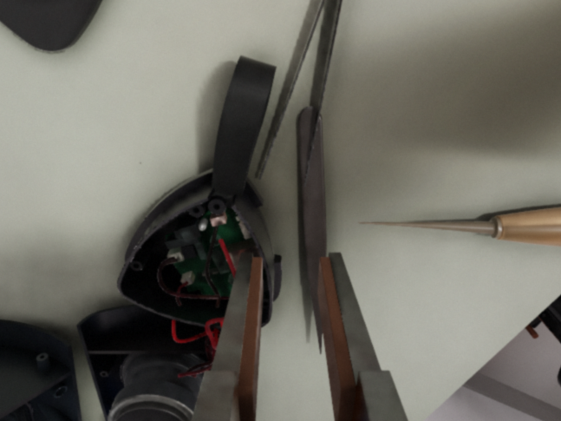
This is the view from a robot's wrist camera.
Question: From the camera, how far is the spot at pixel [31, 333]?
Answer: The camera is 200 mm from the spot at pixel [31, 333].

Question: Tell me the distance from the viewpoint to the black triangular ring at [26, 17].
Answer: It's roughly 127 mm from the lens.

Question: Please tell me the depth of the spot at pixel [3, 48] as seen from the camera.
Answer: Looks like 138 mm.

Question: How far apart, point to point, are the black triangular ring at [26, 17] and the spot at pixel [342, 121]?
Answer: They're about 120 mm apart.

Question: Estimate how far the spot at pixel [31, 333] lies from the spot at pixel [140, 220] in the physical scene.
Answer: Just about 93 mm.

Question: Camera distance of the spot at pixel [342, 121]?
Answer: Around 151 mm.

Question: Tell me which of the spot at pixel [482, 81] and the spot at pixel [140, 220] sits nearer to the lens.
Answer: The spot at pixel [482, 81], I think.

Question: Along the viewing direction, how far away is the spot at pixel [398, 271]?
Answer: Its depth is about 186 mm.

